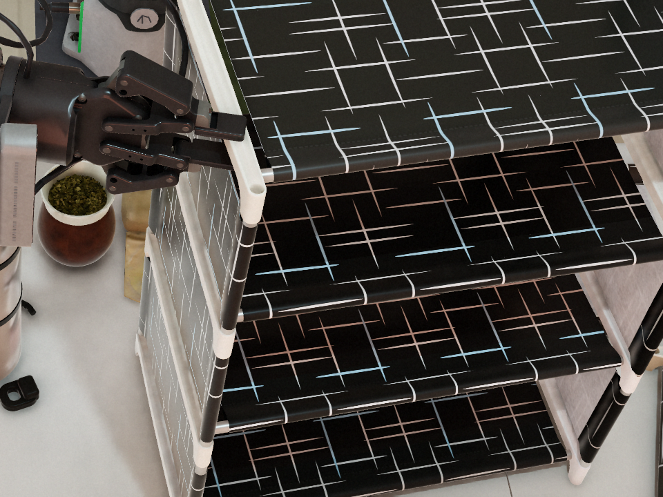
For this image, is the camera closer to pixel (65, 117) or not, when compared with pixel (610, 21)? Yes or no?
yes

For my depth test, please say which of pixel (115, 205) and pixel (479, 137) is the farther object.
Farther: pixel (115, 205)

i need the depth for the black clip located at (31, 393)
I'd estimate 170cm.

How far is pixel (115, 205) located from the black clip located at (31, 393)?
roughly 29cm

Depth of pixel (209, 437) from the viewer?
Maybe 145cm.

Let me check the distance from pixel (479, 137) to pixel (65, 117).
Approximately 32cm.

What depth would a depth sensor at the camera report for pixel (31, 324)?
Roughly 177cm from the viewpoint.

